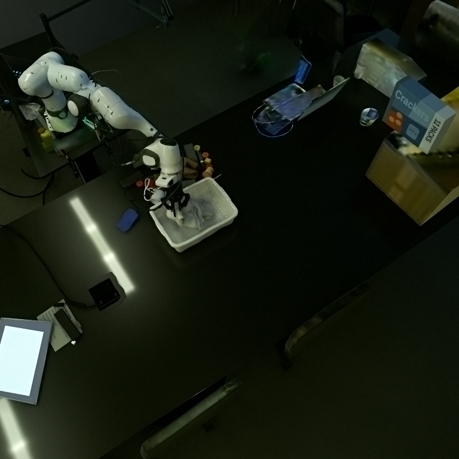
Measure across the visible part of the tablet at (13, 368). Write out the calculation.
True size ≈ 32.0 cm
Opposite edges: (7, 398), (24, 319)
Apparent size = √((24 − 7)² + (398 − 319)²) = 81 px
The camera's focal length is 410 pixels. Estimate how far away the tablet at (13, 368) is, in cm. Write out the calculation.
Distance = focal length × true size / apparent size = 410 × 32.0 / 81 = 162.0 cm
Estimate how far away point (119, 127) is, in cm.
178.9
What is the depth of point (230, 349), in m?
1.725
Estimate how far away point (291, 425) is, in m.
2.225
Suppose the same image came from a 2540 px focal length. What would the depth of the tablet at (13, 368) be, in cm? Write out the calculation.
Distance = focal length × true size / apparent size = 2540 × 32.0 / 81 = 1003.5 cm
